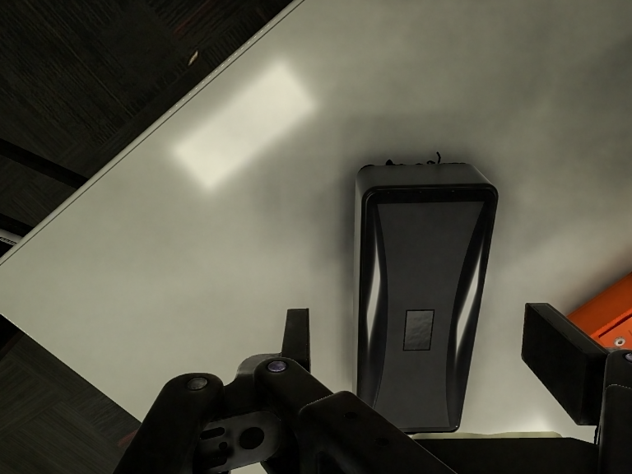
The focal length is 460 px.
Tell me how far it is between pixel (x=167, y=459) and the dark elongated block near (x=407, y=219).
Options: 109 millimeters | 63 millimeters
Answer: 109 millimeters
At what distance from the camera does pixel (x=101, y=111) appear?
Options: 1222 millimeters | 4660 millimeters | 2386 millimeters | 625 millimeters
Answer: 1222 millimeters
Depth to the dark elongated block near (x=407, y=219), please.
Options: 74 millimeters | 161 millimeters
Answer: 161 millimeters
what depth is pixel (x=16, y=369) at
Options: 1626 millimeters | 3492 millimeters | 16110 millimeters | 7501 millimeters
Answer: 1626 millimeters
